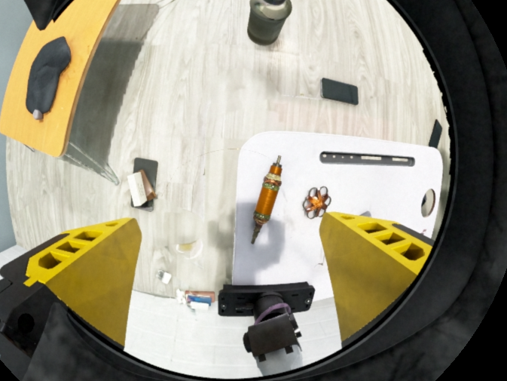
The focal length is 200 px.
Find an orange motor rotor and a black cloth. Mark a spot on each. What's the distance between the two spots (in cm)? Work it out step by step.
Orange motor rotor: pixel (270, 192), depth ≈ 32.4 cm
Black cloth: pixel (42, 65), depth ≈ 31.4 cm
Difference across the image ≈ 61.1 cm
Depth difference = 32.4 − 31.4 = 1.0 cm
Distance = √(difference across the image² + depth difference²) = √(61.1² + 1.0²) = 61.1 cm
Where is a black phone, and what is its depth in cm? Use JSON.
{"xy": [327, 90], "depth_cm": 56.9}
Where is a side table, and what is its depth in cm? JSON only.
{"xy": [85, 32], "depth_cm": 33.7}
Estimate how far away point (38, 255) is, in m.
0.045
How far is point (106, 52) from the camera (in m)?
0.566
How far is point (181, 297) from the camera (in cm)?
61.3
